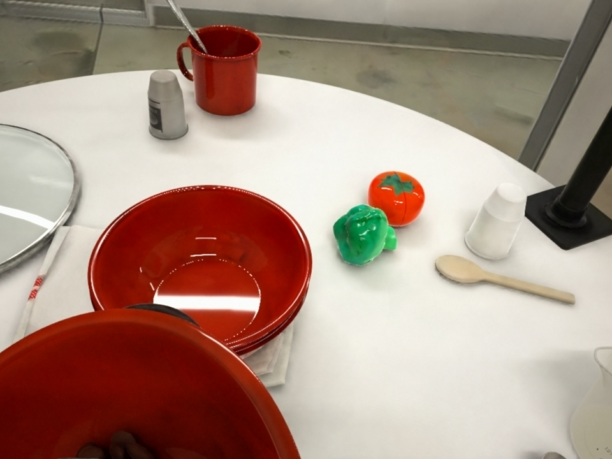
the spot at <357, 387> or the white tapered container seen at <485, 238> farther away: white tapered container seen at <485, 238>
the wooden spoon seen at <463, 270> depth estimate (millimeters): 498
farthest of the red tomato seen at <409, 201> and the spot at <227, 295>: red tomato seen at <409, 201>
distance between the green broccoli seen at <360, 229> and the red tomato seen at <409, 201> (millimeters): 73
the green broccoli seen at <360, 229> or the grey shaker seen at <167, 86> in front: green broccoli
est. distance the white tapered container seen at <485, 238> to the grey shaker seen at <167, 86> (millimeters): 368
